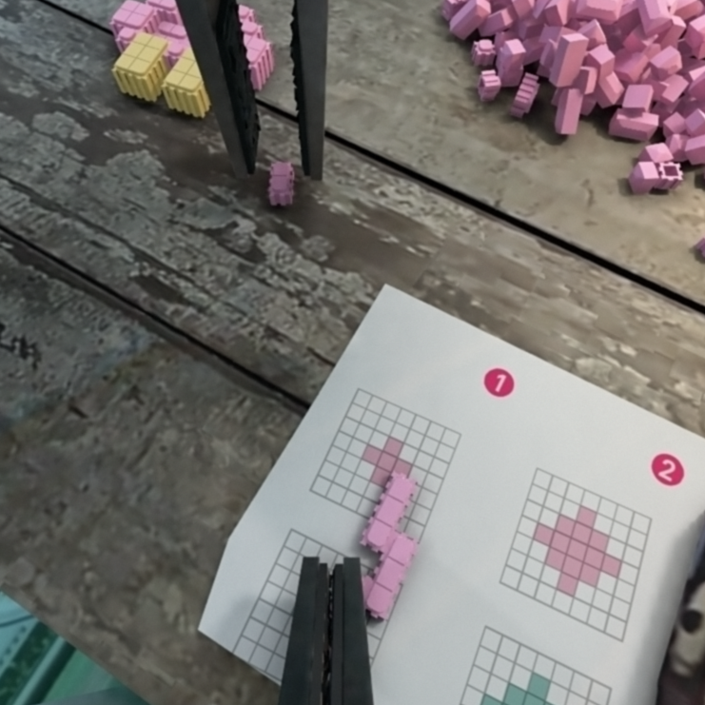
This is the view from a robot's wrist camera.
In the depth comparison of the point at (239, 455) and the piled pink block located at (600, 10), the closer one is the point at (239, 455).
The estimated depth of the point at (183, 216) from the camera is 7.5 in.
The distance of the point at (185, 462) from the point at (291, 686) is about 3.0 in.
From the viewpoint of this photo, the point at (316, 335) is 6.8 in away.
